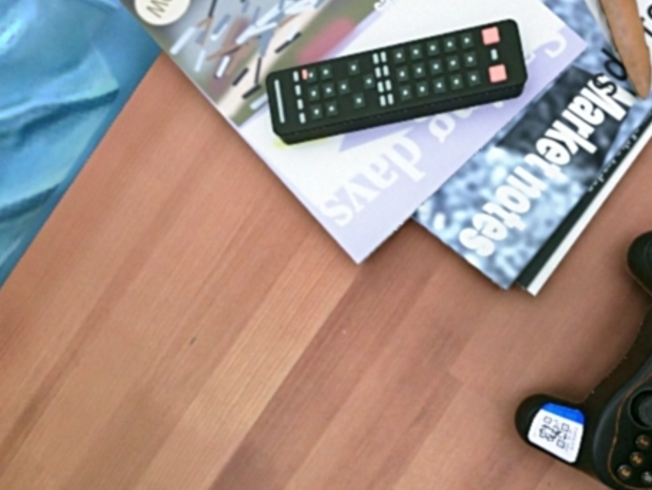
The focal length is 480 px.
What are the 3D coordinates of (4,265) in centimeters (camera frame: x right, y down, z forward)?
(-36.8, 2.9, 63.1)

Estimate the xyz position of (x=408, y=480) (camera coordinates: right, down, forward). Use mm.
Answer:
(55, 154, 297)

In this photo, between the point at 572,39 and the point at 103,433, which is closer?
the point at 572,39

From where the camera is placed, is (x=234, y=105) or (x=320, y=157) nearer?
(x=320, y=157)

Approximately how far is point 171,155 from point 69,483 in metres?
0.246

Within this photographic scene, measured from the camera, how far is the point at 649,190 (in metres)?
0.291

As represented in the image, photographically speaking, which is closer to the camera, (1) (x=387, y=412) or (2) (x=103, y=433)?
(1) (x=387, y=412)

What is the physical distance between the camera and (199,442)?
339 millimetres

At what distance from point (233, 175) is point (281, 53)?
8.8 cm

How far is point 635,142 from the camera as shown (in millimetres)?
292

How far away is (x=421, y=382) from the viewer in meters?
0.307

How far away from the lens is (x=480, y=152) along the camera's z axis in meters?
0.312

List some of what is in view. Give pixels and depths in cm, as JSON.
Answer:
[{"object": "black gamepad", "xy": [635, 440], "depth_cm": 22.8}, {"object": "magazine", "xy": [537, 147], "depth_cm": 30.3}, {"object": "black remote control", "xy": [348, 82], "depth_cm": 31.8}]

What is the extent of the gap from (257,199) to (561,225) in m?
0.207

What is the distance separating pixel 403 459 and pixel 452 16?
29.2 centimetres

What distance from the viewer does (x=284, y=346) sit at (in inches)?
13.18

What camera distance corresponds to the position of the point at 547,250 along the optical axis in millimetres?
295

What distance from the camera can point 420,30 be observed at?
33.2 cm
